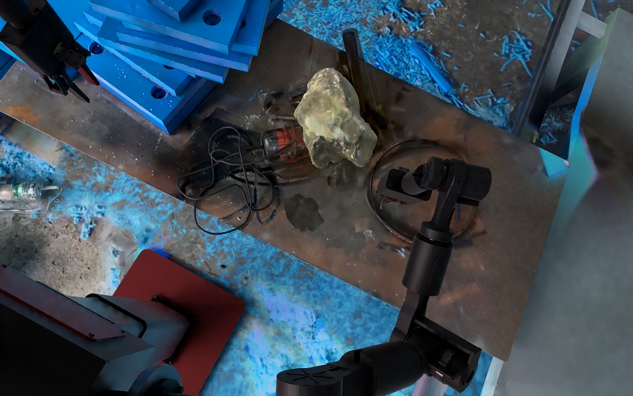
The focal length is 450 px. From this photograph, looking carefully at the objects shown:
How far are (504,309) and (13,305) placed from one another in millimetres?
1077

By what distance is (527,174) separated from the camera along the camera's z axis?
1.292m

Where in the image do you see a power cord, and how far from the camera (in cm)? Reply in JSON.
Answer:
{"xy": [252, 163], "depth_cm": 113.0}

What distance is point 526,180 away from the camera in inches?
50.65

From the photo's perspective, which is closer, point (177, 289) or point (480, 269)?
point (480, 269)

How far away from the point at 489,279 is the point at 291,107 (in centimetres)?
70.7

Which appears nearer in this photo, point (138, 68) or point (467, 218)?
point (138, 68)

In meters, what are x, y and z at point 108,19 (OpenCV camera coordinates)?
(-0.480, -0.411, 1.047)

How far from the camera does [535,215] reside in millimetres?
1263

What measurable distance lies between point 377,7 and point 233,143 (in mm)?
1379

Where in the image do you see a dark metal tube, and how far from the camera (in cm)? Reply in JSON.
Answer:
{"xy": [352, 42], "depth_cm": 128.0}

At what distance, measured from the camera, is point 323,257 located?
116.1 centimetres

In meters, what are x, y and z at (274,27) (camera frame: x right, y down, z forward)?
(-0.121, -0.494, 1.315)

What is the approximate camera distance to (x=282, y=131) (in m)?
1.152

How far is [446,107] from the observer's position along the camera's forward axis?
1.316 metres

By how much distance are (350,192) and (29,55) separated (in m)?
0.764

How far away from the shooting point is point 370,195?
1.207 metres

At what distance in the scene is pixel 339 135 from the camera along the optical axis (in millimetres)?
1148
